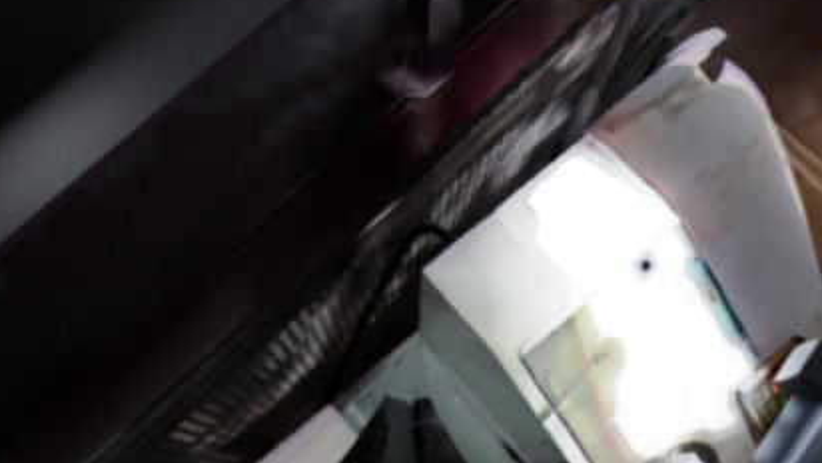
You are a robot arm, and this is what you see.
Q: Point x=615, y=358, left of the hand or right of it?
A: right
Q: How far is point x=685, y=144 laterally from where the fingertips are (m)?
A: right: 0.138
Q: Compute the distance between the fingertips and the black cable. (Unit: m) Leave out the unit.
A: 0.385
